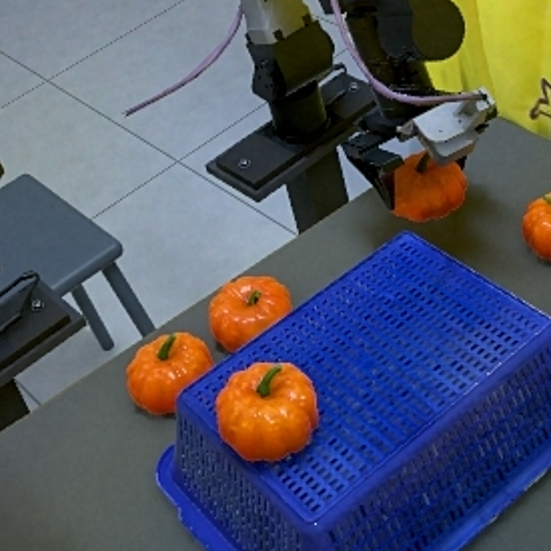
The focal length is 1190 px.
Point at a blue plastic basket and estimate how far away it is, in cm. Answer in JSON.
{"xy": [317, 547], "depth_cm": 86.9}
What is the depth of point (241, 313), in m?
1.137
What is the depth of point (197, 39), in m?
3.155
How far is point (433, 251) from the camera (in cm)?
107.1
